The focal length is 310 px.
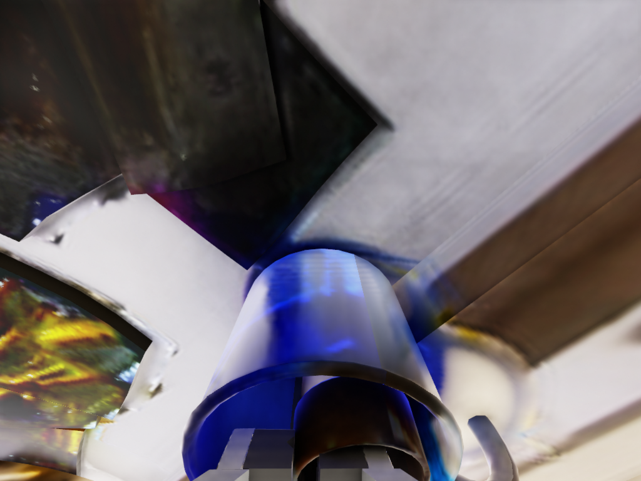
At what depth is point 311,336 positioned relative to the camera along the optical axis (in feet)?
0.220

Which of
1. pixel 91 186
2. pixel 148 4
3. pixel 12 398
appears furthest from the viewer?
pixel 12 398

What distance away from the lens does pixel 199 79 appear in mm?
81

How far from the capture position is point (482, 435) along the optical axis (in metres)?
0.098

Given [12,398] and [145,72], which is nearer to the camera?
[145,72]

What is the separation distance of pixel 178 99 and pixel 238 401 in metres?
0.090

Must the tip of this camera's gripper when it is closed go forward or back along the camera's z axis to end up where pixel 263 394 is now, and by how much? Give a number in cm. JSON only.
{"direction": "forward", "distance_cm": 3.2}

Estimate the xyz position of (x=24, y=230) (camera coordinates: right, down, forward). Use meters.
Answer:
(-0.097, -0.003, 0.101)

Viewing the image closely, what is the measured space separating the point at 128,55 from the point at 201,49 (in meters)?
0.019

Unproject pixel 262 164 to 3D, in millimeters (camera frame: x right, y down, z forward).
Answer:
(-17, -22, 91)

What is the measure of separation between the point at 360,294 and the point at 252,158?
0.162ft

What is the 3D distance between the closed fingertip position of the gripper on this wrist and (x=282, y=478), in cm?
2.1

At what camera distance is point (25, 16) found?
0.076 meters

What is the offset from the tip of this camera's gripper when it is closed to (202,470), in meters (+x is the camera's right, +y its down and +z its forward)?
(-0.025, 0.001, -0.003)

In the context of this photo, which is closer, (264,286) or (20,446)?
(264,286)

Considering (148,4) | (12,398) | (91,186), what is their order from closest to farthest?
(148,4) < (91,186) < (12,398)

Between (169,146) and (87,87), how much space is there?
0.94 inches

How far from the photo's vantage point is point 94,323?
4.59 inches

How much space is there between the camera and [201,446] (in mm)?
75

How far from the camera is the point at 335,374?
0.057 meters

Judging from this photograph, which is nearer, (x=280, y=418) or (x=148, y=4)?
(x=148, y=4)

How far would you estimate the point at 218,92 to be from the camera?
83 millimetres

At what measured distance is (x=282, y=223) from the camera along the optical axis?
0.101 m

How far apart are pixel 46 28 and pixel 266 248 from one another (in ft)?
0.262

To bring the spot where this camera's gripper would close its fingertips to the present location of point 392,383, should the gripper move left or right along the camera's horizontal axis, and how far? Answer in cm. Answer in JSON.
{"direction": "right", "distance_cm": 1.7}

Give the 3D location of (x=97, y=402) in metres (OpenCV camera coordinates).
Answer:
(-0.097, 0.070, 0.136)

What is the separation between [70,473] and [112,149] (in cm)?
17.9
